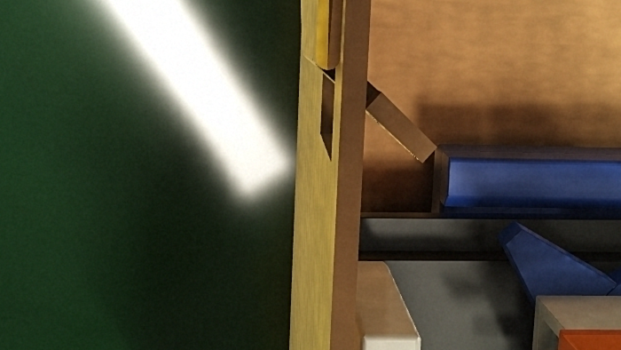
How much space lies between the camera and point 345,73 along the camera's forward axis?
9.3 cm

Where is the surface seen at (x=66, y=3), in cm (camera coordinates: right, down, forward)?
(-4.7, -3.3, 18.1)

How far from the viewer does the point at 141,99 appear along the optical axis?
186mm

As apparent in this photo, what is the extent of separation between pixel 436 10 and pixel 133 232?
75 millimetres

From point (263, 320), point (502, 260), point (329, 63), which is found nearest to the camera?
point (329, 63)

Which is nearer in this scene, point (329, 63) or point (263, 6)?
point (329, 63)

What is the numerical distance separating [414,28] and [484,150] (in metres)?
0.027

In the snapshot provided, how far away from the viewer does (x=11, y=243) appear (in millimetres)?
191

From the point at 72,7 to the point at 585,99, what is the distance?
103 millimetres

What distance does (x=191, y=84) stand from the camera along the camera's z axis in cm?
18.6

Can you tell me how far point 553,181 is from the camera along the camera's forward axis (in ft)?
0.577

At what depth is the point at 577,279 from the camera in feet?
0.556

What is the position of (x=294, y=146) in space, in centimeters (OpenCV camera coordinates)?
(-0.3, -0.6, 19.0)

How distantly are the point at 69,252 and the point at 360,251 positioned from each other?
60 mm

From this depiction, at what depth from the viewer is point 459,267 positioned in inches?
6.87

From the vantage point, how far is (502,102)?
7.38 inches

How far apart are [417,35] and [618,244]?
5.6 centimetres

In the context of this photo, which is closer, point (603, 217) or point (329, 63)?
point (329, 63)

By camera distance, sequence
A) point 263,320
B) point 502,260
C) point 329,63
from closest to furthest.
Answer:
1. point 329,63
2. point 502,260
3. point 263,320

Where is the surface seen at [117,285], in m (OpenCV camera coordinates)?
(-0.040, 0.023, 0.194)

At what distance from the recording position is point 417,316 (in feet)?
0.578

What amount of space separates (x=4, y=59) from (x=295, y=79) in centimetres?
5.7

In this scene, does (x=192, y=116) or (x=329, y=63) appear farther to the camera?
(x=192, y=116)
